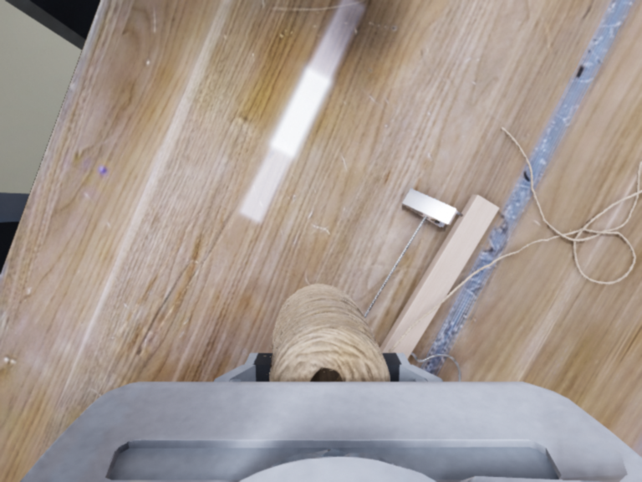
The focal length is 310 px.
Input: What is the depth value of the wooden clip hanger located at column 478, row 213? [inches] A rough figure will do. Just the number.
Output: 13
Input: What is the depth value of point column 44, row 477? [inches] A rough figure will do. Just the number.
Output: 4
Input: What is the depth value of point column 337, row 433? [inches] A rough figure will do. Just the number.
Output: 4
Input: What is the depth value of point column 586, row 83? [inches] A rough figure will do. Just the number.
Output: 12
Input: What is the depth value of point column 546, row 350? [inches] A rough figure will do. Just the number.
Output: 14
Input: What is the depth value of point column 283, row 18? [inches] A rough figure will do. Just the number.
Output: 12
